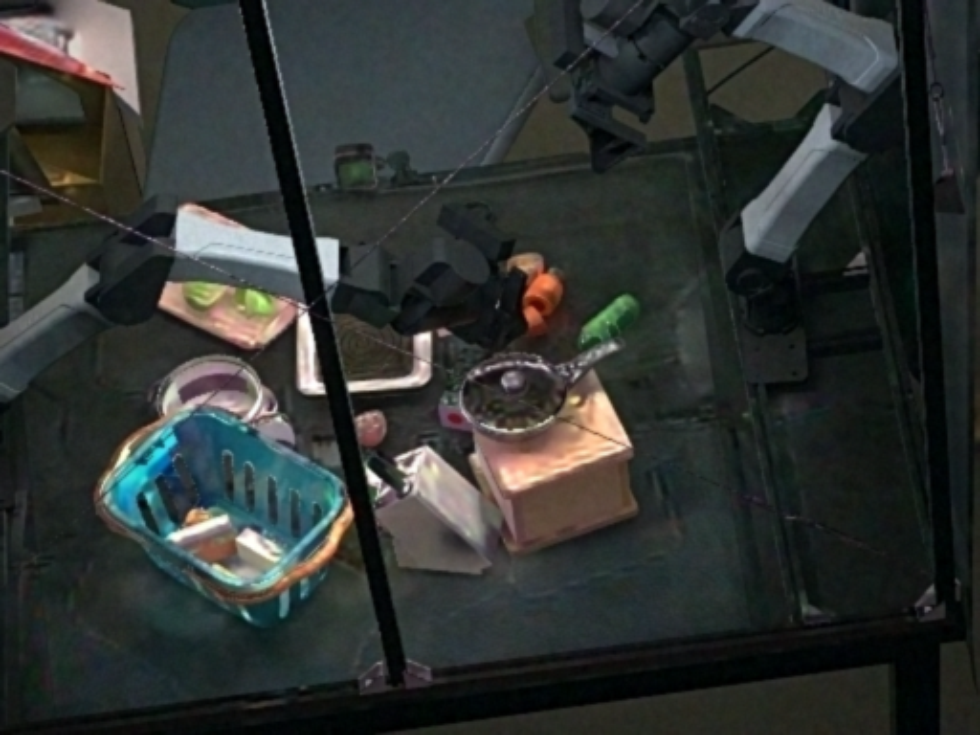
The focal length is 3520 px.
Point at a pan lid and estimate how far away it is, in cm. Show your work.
Position in the image: (510, 370)
Edge pixels: (461, 394), (566, 394)
Size in pixels = 566 - 461 = 105 px
Real size ≈ 11.3 cm
Depth = focal length × real size / size in pixels = 3520 × 11.3 / 105 = 378.8 cm
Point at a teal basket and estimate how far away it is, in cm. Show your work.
Position in the image: (232, 435)
Edge pixels: (180, 581), (265, 434)
Size in pixels = √((265 - 180)² + (581 - 434)²) = 170 px
Real size ≈ 18.7 cm
Depth = focal length × real size / size in pixels = 3520 × 18.7 / 170 = 387.2 cm
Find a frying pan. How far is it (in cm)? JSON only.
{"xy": [611, 347], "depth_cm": 385.4}
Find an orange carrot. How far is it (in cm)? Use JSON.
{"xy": [546, 299], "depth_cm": 404.9}
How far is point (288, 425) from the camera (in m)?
3.967
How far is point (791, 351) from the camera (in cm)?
398.0
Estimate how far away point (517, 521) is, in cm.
382.6
